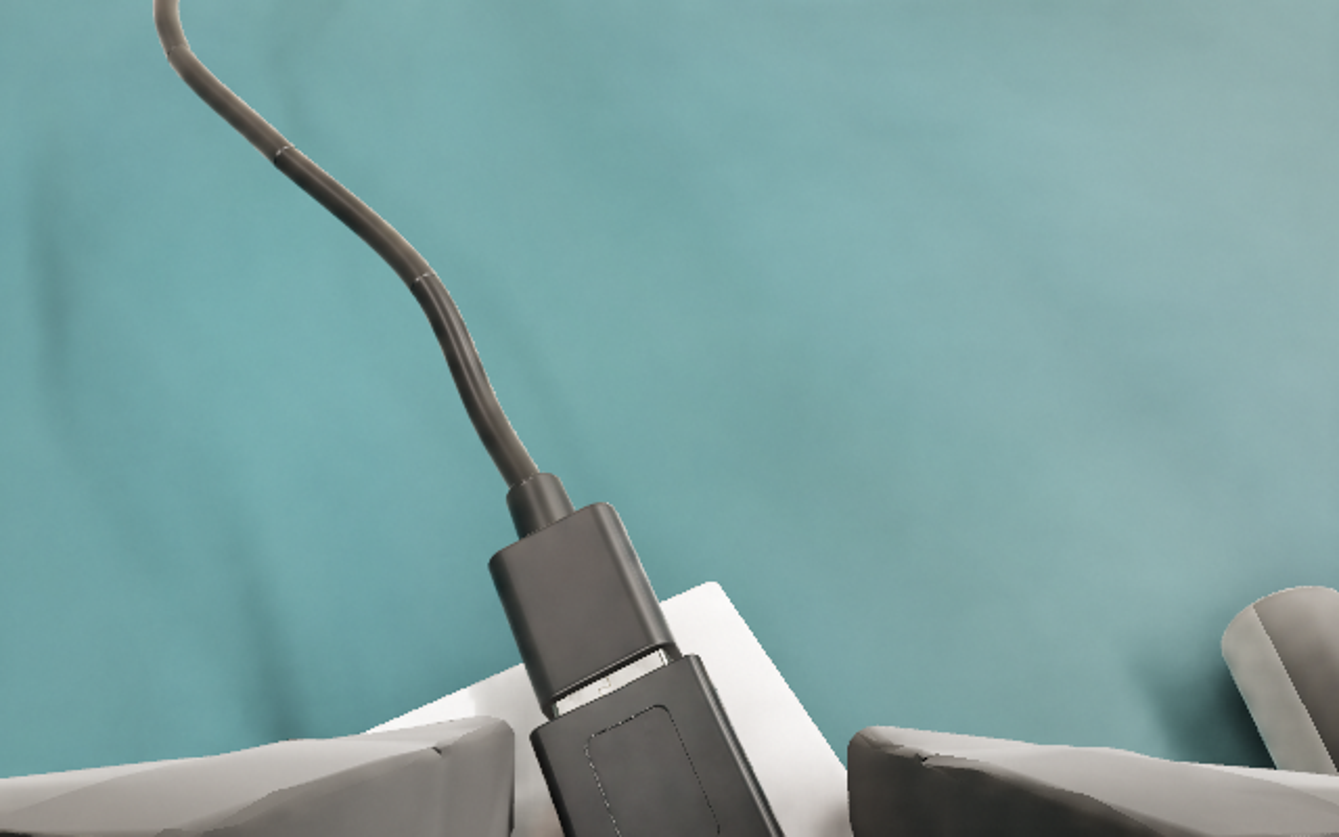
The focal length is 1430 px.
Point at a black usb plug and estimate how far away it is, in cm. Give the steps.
Location: (599, 601)
Edges: (504, 613), (635, 554)
Span in pixels = sqrt((635 - 504)^2 + (613 - 554)^2) = 144 px
Physical span: about 1.4 cm
Depth = focal length * physical span / span in pixels = 1430 * 1.4 / 144 = 13.9 cm
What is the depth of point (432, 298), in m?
0.166
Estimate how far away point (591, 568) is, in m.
0.139
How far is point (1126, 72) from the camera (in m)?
0.271
